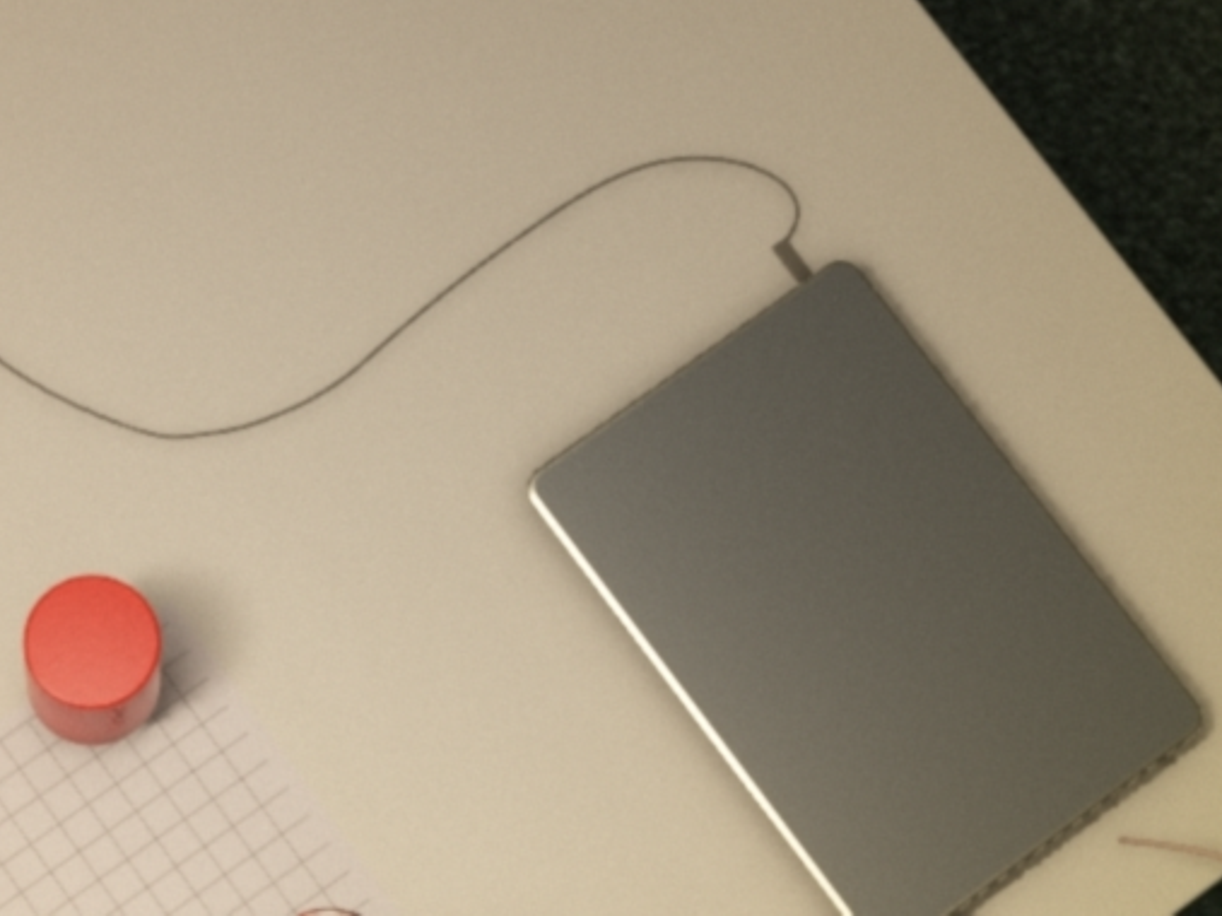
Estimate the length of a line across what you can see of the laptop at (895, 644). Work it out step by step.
Real span ≈ 30.3 cm
Opposite edges: (684, 365), (1046, 845)
Span in pixels = √((1046 - 684)² + (845 - 365)²) = 601 px
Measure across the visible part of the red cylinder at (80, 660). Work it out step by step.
Real span ≈ 6.5 cm
Opposite edges: (24, 660), (159, 660)
Span in pixels = 159 - 24 = 135 px
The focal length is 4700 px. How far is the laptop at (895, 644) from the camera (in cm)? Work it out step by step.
Distance = focal length × real span / span in pixels = 4700 × 30.3 / 601 = 237.0 cm
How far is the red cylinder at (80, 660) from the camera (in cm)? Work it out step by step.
Distance = focal length × real span / span in pixels = 4700 × 6.5 / 135 = 226.3 cm
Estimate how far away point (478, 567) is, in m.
2.38
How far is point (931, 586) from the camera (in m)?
2.38
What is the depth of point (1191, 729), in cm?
236.6
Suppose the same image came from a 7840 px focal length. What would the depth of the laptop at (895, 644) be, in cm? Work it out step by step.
Distance = focal length × real span / span in pixels = 7840 × 30.3 / 601 = 395.3 cm
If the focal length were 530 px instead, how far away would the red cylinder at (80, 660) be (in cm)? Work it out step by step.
Distance = focal length × real span / span in pixels = 530 × 6.5 / 135 = 25.5 cm
